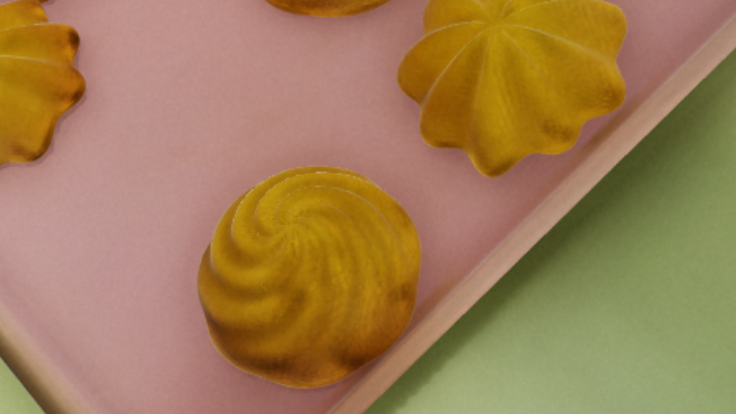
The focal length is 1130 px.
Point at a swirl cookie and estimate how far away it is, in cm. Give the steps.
Position in the image: (335, 309)
Opposite edges: (261, 377), (362, 175)
Size in pixels = √((362 − 261)² + (377 − 175)²) = 226 px
Real size ≈ 4.1 cm
Depth = focal length × real size / size in pixels = 1130 × 4.1 / 226 = 20.5 cm
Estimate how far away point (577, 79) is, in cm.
20.2
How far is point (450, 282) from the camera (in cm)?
20.4
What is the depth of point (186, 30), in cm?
24.3
